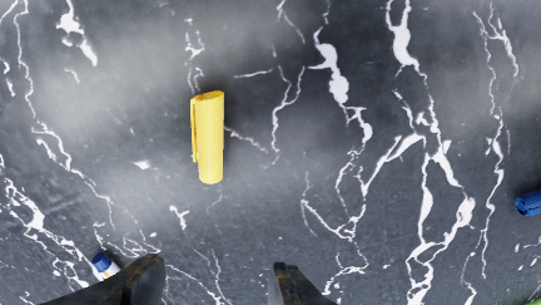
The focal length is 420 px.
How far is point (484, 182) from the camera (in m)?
0.204
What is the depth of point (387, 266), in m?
0.239
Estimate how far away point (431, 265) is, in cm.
24.0
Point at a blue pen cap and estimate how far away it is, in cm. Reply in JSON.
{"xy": [536, 205], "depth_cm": 19.8}
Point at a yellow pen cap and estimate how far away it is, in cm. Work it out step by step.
Location: (208, 143)
Edges: (207, 93), (207, 183)
Apparent span = 183 - 93 = 90 px
True span ≈ 4.1 cm
Distance = focal length · true span / apparent span = 420 · 4.1 / 90 = 19.1 cm
